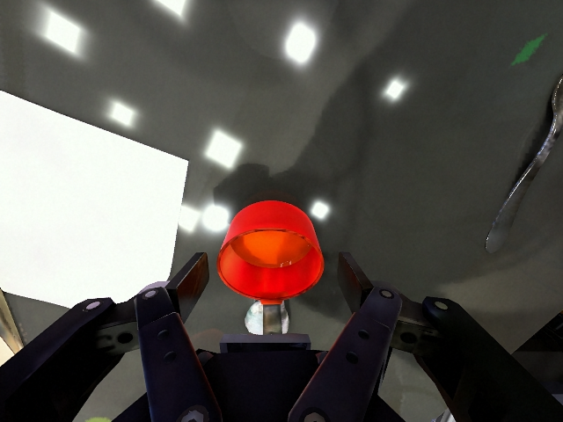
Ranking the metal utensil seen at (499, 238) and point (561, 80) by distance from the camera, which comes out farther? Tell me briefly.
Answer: The metal utensil seen at (499, 238), I'd say.
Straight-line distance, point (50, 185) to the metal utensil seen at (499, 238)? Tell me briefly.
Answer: About 37.7 centimeters, straight-line.
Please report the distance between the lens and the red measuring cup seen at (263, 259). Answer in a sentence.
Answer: The depth is 16.8 centimeters.
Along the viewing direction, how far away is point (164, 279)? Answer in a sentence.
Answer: I'd estimate 17.3 centimeters.
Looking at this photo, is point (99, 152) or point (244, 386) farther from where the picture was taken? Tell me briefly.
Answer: Looks like point (99, 152).
